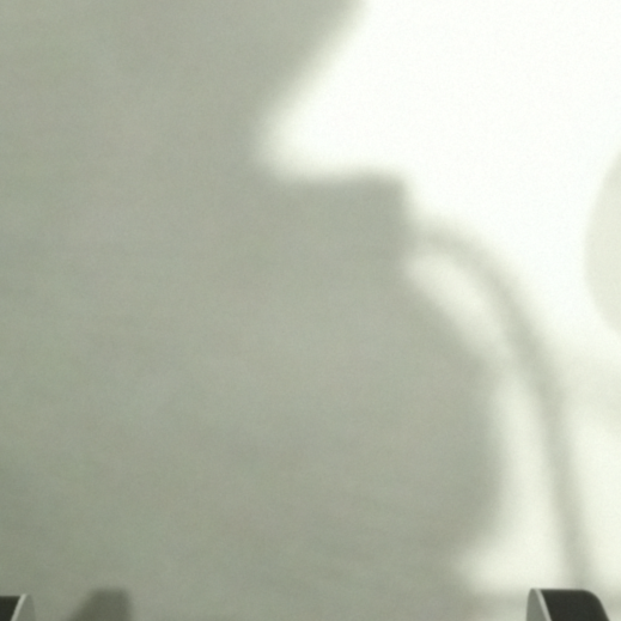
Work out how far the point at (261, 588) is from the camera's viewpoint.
25.9cm
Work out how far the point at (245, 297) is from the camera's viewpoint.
23.2cm
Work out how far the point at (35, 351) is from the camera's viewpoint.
23.6cm
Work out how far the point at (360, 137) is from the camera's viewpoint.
22.1cm
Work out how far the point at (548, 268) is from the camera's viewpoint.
23.2cm
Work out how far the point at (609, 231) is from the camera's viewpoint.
22.9cm
